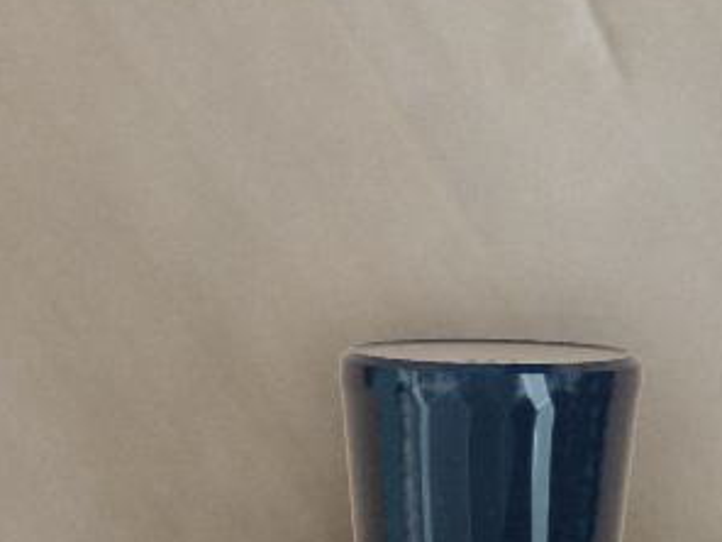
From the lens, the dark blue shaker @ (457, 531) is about 7.2 centimeters away.
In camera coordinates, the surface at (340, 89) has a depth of 11.2 centimeters.
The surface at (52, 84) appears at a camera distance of 11.2 centimeters.
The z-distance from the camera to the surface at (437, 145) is 11.2 centimeters.
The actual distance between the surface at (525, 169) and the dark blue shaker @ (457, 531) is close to 4.9 centimeters.
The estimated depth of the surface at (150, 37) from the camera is 11.2 centimeters.
